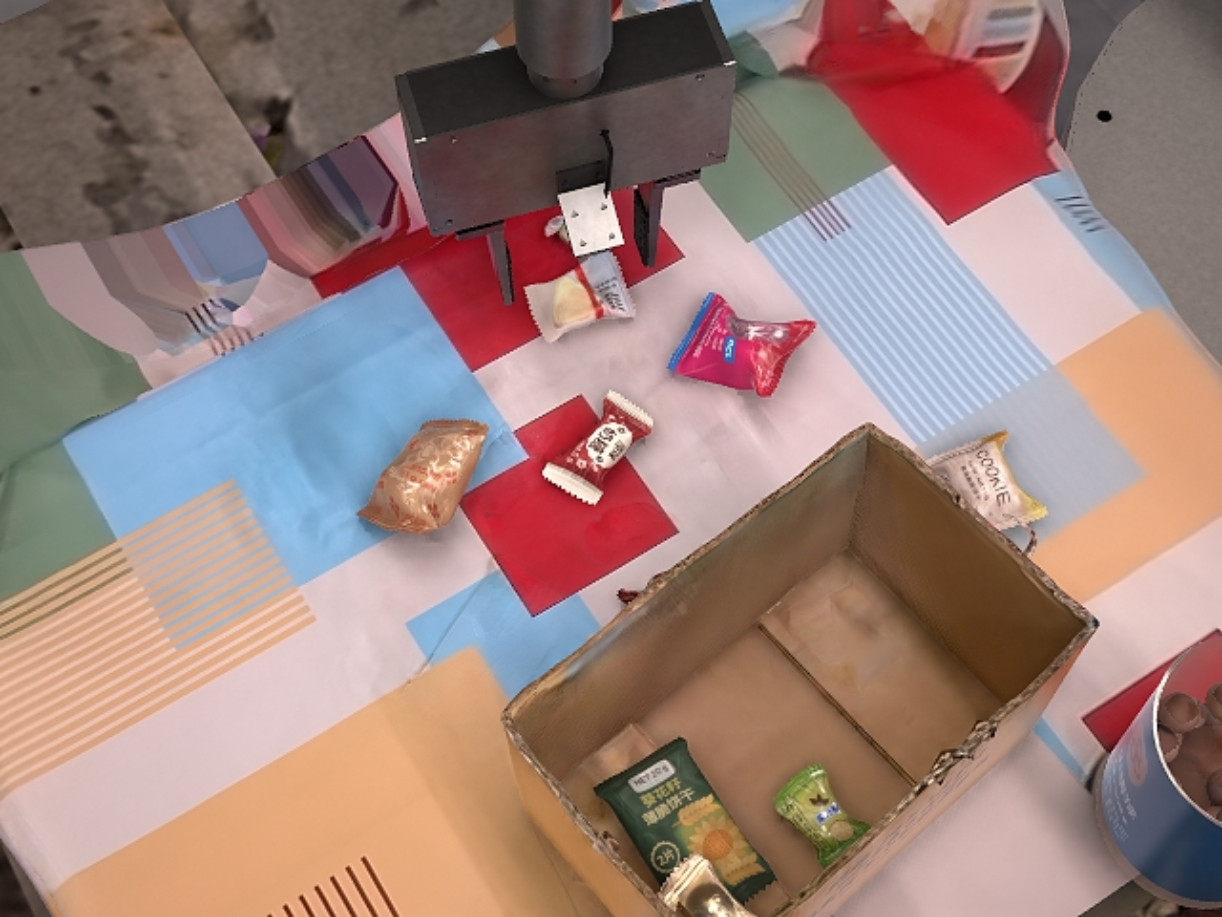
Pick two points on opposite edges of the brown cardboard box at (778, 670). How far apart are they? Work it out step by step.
Physical size ≈ 18.6 cm
Edges: (685, 557), (916, 838)
Size in the image = √((916 - 685)² + (838 - 557)²) = 364 px
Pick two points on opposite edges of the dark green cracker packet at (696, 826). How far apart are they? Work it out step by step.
Physical size ≈ 4.9 cm
Edges: (645, 861), (725, 808)
Size in the image = √((725 - 645)² + (861 - 808)²) = 96 px
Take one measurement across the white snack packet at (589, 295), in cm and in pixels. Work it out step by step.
Physical size ≈ 6.0 cm
Edges: (532, 318), (624, 282)
Size in the image = √((624 - 532)² + (318 - 282)²) = 99 px
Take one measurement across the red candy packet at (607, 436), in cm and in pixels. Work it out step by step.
Physical size ≈ 6.4 cm
Edges: (566, 490), (632, 405)
Size in the image = √((632 - 566)² + (490 - 405)²) = 108 px
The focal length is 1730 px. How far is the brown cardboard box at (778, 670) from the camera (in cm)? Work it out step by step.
Distance = focal length · physical size / size in the image = 1730 · 18.6 / 364 = 88.4 cm
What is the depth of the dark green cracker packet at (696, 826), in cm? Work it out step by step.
Distance = focal length · physical size / size in the image = 1730 · 4.9 / 96 = 88.3 cm
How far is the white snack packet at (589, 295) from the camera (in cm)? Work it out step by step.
Distance = focal length · physical size / size in the image = 1730 · 6.0 / 99 = 104.8 cm
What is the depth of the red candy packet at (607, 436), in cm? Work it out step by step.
Distance = focal length · physical size / size in the image = 1730 · 6.4 / 108 = 102.5 cm
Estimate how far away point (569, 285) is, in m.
1.054
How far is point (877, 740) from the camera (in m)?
0.917
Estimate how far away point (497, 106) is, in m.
0.849
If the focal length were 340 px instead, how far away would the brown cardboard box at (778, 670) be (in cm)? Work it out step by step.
Distance = focal length · physical size / size in the image = 340 · 18.6 / 364 = 17.4 cm
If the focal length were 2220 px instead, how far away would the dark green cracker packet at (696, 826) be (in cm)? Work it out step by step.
Distance = focal length · physical size / size in the image = 2220 · 4.9 / 96 = 113.3 cm
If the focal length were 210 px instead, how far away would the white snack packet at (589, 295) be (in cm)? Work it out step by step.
Distance = focal length · physical size / size in the image = 210 · 6.0 / 99 = 12.7 cm
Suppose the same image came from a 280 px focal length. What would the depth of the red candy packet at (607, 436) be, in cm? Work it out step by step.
Distance = focal length · physical size / size in the image = 280 · 6.4 / 108 = 16.6 cm
